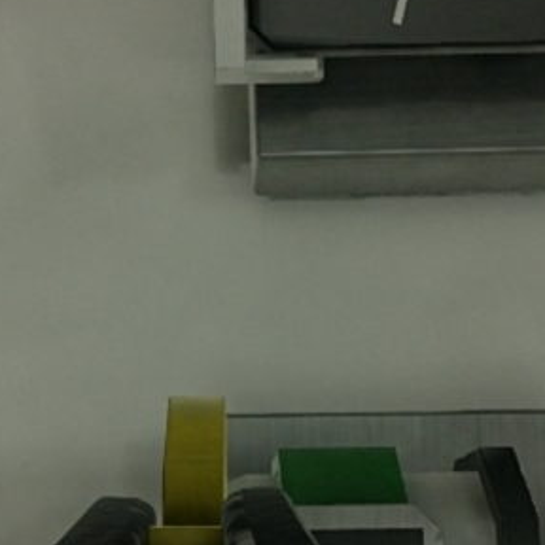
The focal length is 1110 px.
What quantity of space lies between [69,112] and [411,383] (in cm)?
11.0

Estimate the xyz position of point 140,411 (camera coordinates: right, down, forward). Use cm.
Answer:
(-3.1, 3.3, 26.2)

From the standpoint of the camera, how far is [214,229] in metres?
0.276

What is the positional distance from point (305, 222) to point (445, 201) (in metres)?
0.036

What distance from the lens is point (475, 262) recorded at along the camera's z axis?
0.908 ft

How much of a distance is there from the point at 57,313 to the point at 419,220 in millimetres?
92

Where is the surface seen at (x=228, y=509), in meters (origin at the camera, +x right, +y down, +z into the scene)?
(-0.004, 0.023, 0.106)

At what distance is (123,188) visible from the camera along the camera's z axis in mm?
278

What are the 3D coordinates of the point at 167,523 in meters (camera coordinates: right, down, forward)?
(-0.012, 0.028, 0.124)

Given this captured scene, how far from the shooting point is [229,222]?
277 millimetres

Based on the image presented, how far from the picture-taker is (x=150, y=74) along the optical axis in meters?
0.287

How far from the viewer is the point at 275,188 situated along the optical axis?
0.888ft

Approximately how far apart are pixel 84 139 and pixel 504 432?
0.414 feet

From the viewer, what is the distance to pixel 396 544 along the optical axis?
16.2 cm

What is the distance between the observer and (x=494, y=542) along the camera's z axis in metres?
0.175

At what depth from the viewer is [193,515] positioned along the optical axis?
124 millimetres
